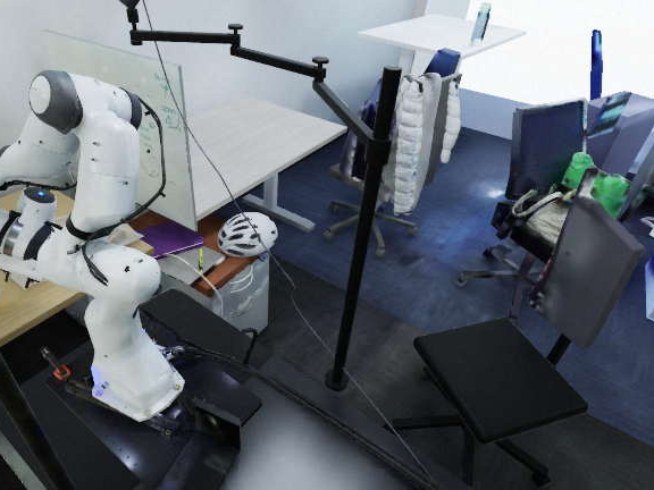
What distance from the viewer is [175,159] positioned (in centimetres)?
155.0

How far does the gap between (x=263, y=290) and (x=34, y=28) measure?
1.405 m

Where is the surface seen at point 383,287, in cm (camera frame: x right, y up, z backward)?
(31.1, -24.2, -258.1)

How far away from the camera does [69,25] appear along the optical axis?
174.1 centimetres

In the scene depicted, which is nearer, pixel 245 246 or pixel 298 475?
pixel 298 475

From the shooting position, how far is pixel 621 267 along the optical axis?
1.418m

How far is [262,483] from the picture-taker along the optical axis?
37.01 inches

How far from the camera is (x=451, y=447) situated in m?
1.854

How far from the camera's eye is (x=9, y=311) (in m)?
1.248

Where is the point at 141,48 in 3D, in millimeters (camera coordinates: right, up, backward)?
(-891, 943, -2060)

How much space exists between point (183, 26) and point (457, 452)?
7.678ft

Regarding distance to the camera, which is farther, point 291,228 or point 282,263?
point 291,228

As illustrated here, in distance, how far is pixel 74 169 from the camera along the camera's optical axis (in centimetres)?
200.5

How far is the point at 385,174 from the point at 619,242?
4.186ft

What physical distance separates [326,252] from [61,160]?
77.86 inches

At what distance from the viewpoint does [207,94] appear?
253.9 centimetres

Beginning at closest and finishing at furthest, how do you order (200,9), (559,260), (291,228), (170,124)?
(170,124)
(559,260)
(200,9)
(291,228)
